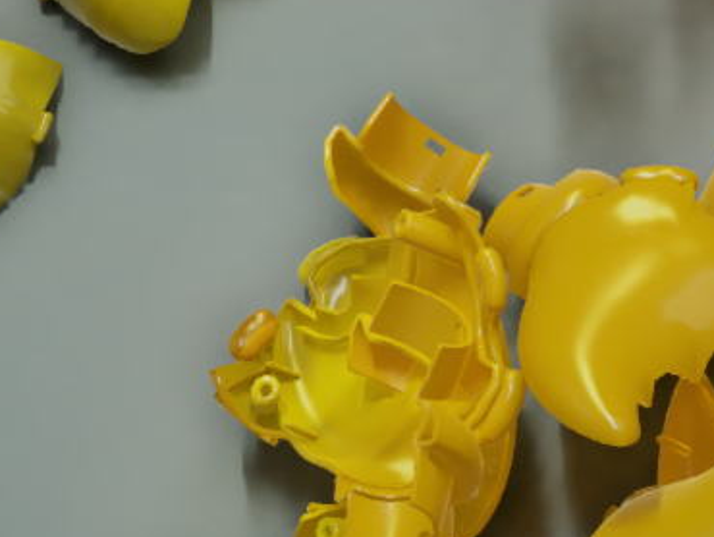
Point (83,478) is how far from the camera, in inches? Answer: 35.3 in
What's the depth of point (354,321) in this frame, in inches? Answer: 34.2 in
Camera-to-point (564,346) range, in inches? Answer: 32.4 in
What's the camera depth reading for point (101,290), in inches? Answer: 35.8 in
